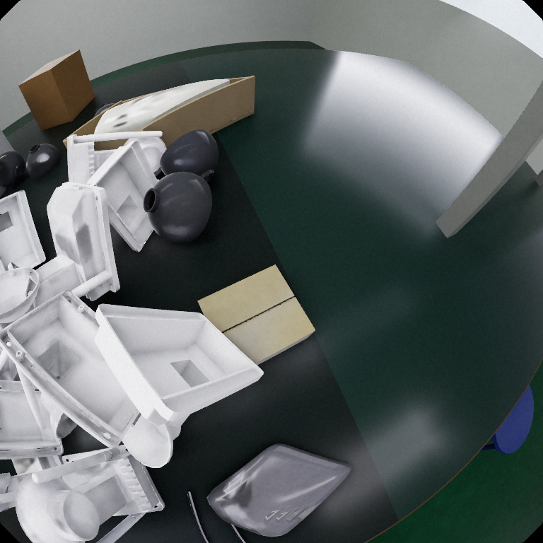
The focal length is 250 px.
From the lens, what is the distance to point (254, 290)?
0.936 ft

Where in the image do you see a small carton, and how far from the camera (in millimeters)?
(69, 78), 435 millimeters

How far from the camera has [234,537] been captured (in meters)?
0.188

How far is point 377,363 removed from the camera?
30.1 cm

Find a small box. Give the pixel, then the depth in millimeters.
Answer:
(254, 300), 280 millimeters

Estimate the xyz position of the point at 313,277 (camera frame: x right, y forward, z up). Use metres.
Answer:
(0.058, 0.348, -0.008)

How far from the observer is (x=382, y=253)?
37.5 cm

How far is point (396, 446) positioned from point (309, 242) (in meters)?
0.316

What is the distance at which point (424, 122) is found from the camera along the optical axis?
2.002ft

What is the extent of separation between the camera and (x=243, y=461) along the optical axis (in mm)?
240

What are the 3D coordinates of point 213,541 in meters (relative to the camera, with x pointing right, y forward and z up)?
(-0.072, 0.182, -0.335)

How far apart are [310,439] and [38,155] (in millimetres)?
775

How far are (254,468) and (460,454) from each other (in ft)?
1.020

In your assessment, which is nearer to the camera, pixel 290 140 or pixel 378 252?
pixel 378 252

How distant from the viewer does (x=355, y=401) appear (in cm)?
27.8

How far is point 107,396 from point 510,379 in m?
0.599

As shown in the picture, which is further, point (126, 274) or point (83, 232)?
point (126, 274)

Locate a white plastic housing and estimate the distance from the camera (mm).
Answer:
(187,355), 244 mm

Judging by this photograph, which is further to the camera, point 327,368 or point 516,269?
point 516,269

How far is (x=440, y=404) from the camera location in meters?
0.276
